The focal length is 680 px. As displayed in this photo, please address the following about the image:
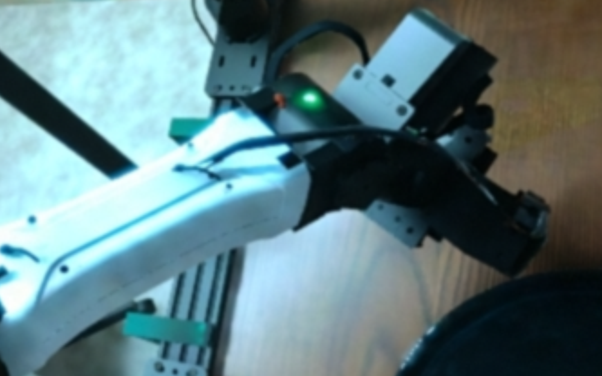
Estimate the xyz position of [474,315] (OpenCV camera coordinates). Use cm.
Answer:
(15.3, 11.5, 66.4)

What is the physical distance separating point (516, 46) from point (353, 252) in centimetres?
27.5

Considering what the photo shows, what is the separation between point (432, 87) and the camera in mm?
432

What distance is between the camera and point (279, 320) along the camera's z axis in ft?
2.341

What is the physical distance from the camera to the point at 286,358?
0.699 metres

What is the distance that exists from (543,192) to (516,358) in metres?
0.159

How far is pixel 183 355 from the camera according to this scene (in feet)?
2.331

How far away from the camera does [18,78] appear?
0.422 meters

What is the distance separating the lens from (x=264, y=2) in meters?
0.783

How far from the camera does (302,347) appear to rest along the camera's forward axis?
2.293ft

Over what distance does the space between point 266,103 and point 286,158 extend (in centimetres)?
4.4

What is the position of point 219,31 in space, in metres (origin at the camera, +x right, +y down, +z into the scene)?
(-0.099, -0.187, 0.803)

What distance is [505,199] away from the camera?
507 millimetres

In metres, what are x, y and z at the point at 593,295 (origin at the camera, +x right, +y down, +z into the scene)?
(0.250, 0.093, 0.655)

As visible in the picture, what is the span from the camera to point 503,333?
66.0 centimetres
